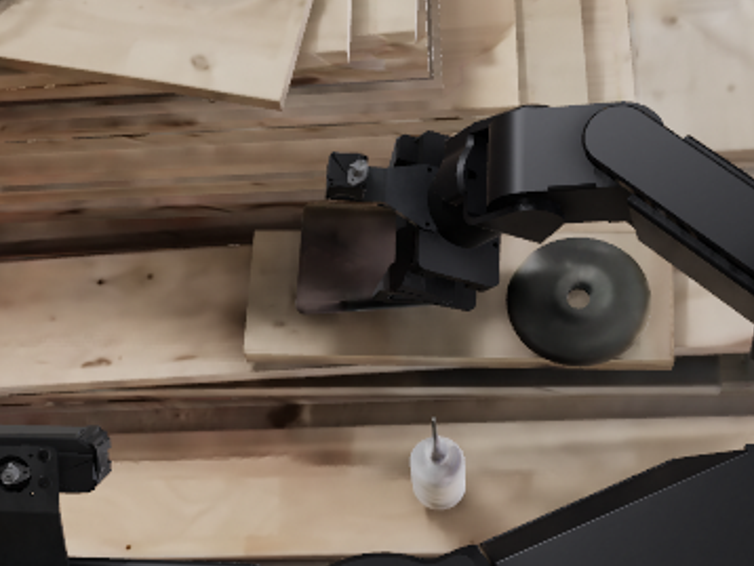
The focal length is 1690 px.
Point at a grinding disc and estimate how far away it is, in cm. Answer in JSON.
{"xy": [546, 318], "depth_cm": 124.3}
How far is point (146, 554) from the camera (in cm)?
133.0
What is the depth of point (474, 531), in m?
1.29
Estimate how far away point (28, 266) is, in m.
1.37
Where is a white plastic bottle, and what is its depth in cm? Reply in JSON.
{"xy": [430, 468], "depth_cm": 123.9}
